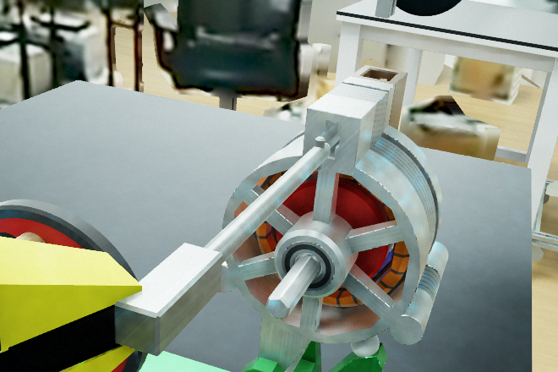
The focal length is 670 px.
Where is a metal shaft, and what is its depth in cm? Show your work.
Position in the image: (274, 305)
Edge pixels: (283, 278), (303, 293)
Size in pixels = √((303 − 283)² + (293 − 278)²) = 25 px
Real size ≈ 1.0 cm
Distance = focal length × real size / size in pixels = 670 × 1.0 / 25 = 26.8 cm
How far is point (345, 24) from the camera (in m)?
2.043
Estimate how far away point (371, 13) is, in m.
2.048
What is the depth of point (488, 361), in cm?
52.9
